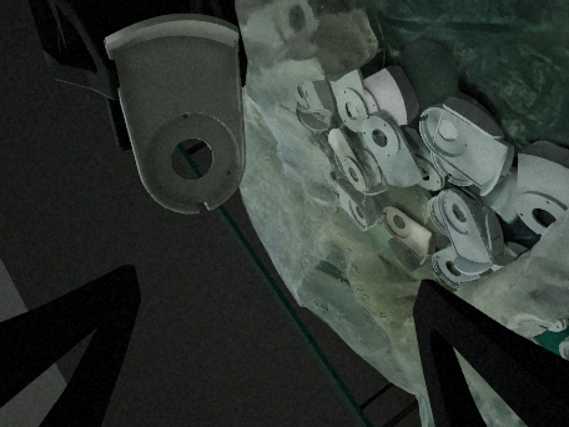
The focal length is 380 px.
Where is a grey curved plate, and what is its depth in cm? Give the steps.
Location: (461, 110)
Edges: (447, 98), (503, 135)
Apparent size = √((503 - 447)² + (135 - 98)²) = 67 px
Physical size ≈ 5.5 cm
Depth = focal length · physical size / apparent size = 380 · 5.5 / 67 = 31.2 cm
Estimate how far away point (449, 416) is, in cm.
9.5
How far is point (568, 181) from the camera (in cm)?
25.8
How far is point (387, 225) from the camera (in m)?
0.54
